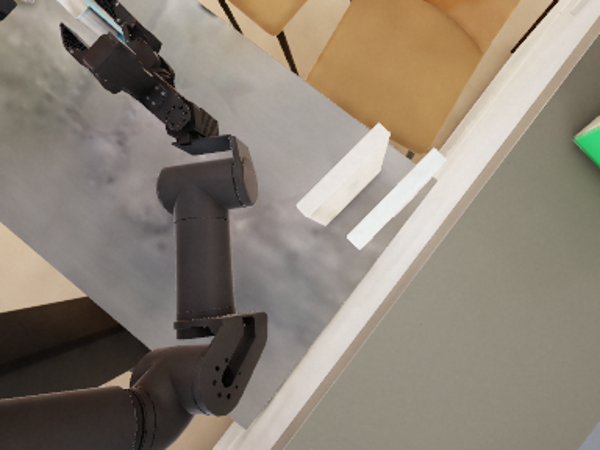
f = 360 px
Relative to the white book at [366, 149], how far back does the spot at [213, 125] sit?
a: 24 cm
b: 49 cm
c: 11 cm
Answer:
c: 11 cm
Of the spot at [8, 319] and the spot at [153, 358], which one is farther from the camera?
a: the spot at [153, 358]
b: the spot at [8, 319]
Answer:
b: the spot at [8, 319]
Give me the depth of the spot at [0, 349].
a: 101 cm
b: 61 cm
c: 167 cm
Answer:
b: 61 cm
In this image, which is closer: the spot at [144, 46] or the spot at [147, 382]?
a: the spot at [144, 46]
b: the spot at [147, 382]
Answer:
b: the spot at [147, 382]
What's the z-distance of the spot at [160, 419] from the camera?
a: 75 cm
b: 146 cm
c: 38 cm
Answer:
c: 38 cm
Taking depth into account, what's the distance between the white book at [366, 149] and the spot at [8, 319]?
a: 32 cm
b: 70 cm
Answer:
b: 70 cm
